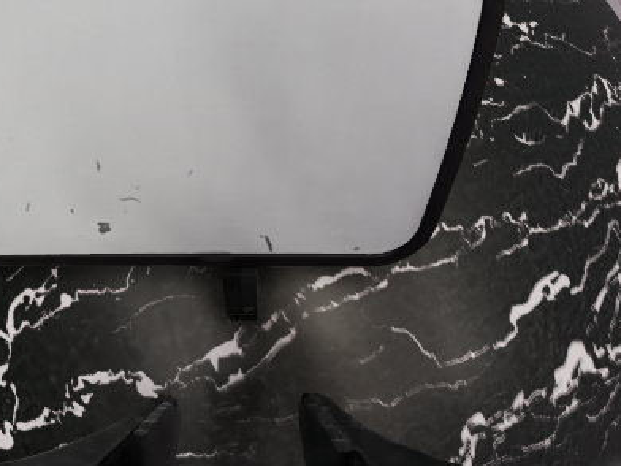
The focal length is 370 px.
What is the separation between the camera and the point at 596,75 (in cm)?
22.1

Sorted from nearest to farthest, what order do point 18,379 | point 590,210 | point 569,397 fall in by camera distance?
point 18,379, point 569,397, point 590,210

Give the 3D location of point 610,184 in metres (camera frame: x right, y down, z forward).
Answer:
(0.214, -0.039, 0.202)

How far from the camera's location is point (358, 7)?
0.07 m

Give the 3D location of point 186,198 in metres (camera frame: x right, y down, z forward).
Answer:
(-0.039, -0.011, 0.111)

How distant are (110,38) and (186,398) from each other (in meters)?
0.14

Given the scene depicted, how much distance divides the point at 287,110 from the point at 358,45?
0.082ft

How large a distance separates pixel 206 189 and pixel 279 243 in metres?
0.03

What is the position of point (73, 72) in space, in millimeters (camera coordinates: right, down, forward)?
(-59, -44, 76)

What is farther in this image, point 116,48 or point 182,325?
point 182,325

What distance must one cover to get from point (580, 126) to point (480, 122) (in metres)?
0.10

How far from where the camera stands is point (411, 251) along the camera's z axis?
133mm

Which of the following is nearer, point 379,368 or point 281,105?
point 281,105

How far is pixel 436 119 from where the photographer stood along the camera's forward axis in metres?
0.10

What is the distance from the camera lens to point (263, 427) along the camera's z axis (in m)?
0.15

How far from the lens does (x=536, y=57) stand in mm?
210

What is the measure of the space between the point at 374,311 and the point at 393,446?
0.10m

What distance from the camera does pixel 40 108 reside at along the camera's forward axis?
3.17 inches

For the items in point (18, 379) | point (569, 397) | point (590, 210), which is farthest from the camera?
point (590, 210)

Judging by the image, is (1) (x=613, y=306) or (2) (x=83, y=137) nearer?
(2) (x=83, y=137)

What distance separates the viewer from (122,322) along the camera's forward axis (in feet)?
0.48

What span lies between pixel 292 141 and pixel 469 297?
124 mm

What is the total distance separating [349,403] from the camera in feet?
0.51
